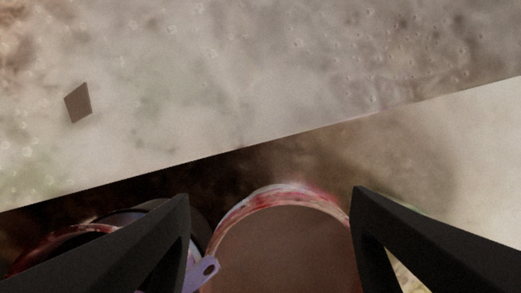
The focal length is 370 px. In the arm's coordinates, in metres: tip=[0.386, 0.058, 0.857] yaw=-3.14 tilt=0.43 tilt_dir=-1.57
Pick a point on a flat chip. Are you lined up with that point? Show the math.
Flat chip: at (75, 101)
Where the gripper would land: (262, 138)
Offset right in the picture: about -0.128 m
Offset up in the picture: about 0.044 m
Picture right, in the arm's axes = (cos(yaw), sin(yaw)) = (cos(-3.14), sin(-3.14)) = (-1.000, -0.002)
Picture up, in the arm's axes = (-sin(yaw), cos(yaw)) = (0.002, -1.000)
Move = offset right * picture right + offset up * picture up = -0.128 * (-1.000, -0.002) + 0.044 * (0.002, -1.000) = (0.128, -0.044) m
Target = tip + move = (0.386, 0.058) + (0.128, -0.044) = (0.514, 0.014) m
Length of the move = sqrt(0.128^2 + (-0.044)^2) = 0.135 m
Lined up (within 0.02 m)? 0.135 >= 0.02, so no
